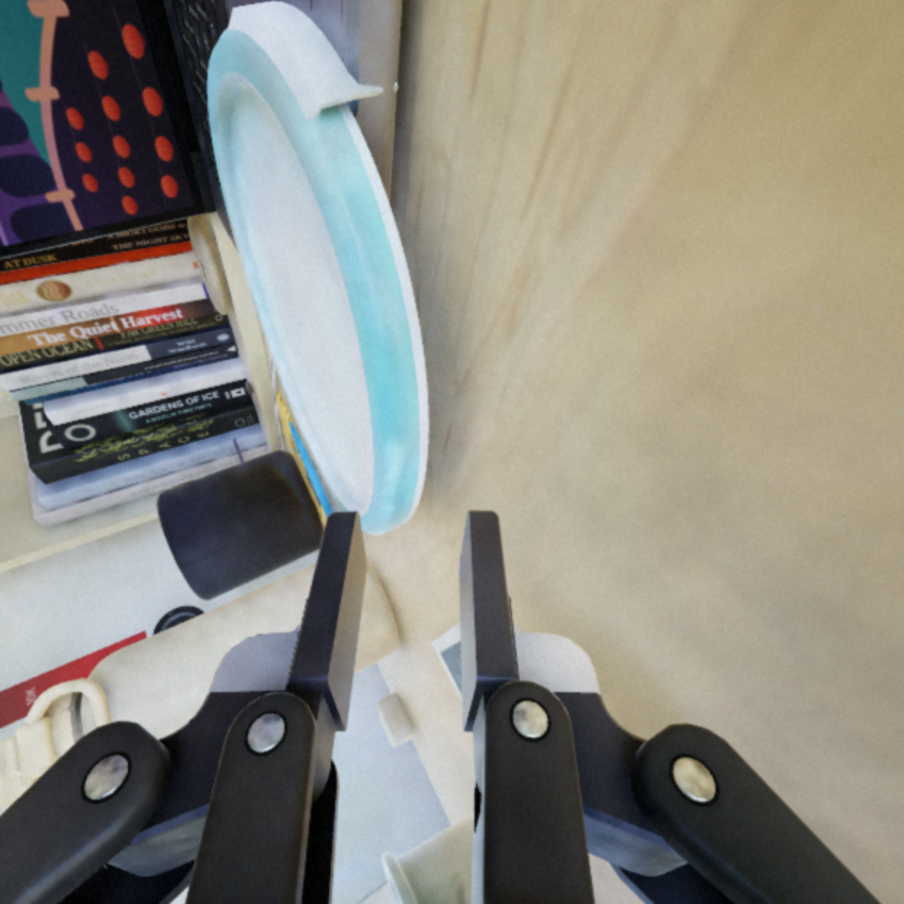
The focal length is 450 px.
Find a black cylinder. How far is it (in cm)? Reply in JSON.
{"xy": [260, 536], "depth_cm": 49.3}
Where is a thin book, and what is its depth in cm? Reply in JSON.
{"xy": [96, 379], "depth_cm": 46.7}
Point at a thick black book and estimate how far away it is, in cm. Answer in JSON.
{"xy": [61, 459], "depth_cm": 50.7}
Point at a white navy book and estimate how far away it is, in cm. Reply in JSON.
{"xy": [93, 364], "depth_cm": 45.5}
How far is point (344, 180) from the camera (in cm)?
9.9
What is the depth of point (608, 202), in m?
0.07
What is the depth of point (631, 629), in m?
0.10
